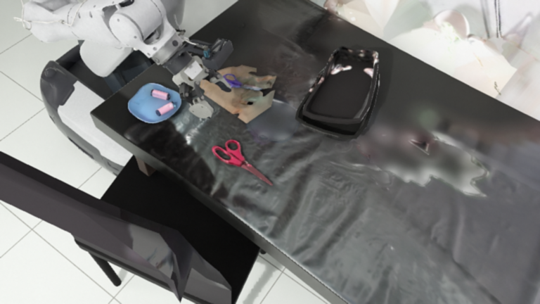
Q: What is the depth value of the purple scissors at [235, 81] in millimeters?
A: 1210
Q: Can you measure the purple scissors at [235, 81] to the red scissors at [238, 155] in millimeters?
A: 243
Q: Work out whether the blue dish at [140, 103] or point [95, 216] is the more distant one.
A: blue dish at [140, 103]
Q: Tell me: point [183, 212] or the black container at [348, 111], which is nearer the camera?
A: black container at [348, 111]
